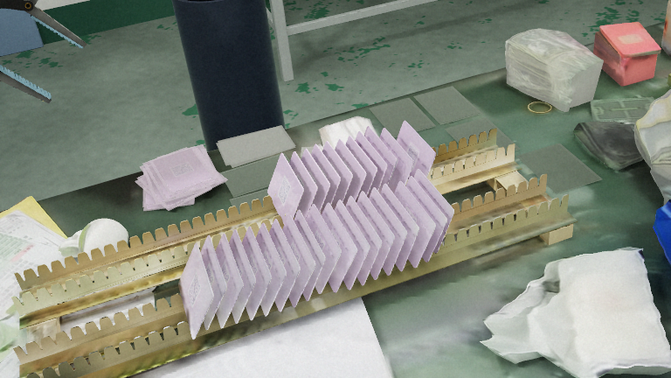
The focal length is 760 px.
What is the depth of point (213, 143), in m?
1.409
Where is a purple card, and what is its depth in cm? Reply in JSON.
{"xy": [289, 190], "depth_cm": 83.9}
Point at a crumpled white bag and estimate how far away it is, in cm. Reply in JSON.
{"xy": [589, 326], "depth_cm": 69.5}
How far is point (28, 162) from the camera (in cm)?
255.1
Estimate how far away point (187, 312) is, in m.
0.737
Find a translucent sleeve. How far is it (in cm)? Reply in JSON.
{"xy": [441, 107], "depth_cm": 108.2}
